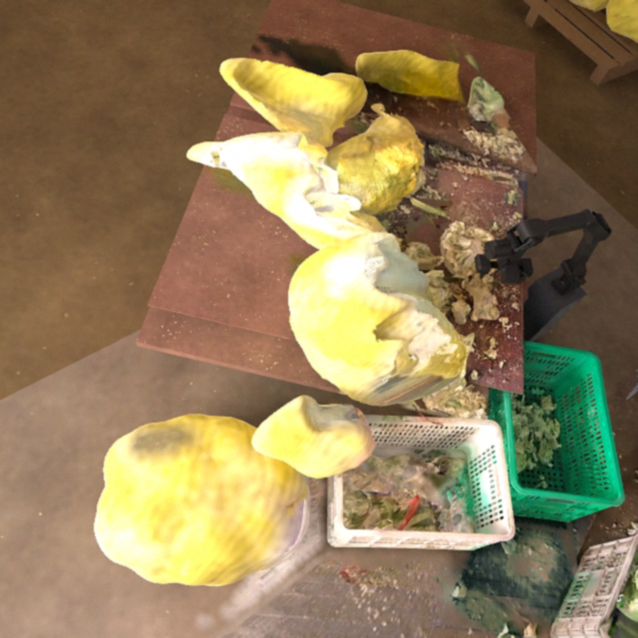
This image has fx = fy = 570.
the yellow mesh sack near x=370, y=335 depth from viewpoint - 1.53 m.
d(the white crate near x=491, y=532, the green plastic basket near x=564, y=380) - 0.69 m.
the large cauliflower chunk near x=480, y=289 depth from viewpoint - 1.93 m.
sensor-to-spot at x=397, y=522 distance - 1.81 m.
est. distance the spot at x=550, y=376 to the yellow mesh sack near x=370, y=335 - 0.97 m.
